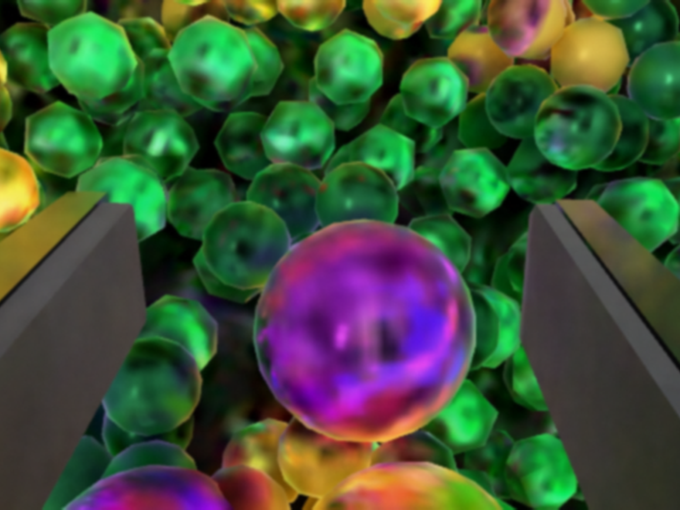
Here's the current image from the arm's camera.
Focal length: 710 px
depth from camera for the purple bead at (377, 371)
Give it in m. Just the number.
0.081

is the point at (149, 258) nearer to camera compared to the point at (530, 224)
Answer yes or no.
No

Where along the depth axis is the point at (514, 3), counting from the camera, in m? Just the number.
0.117

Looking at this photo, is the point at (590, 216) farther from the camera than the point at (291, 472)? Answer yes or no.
No

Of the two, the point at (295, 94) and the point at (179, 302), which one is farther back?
point at (295, 94)

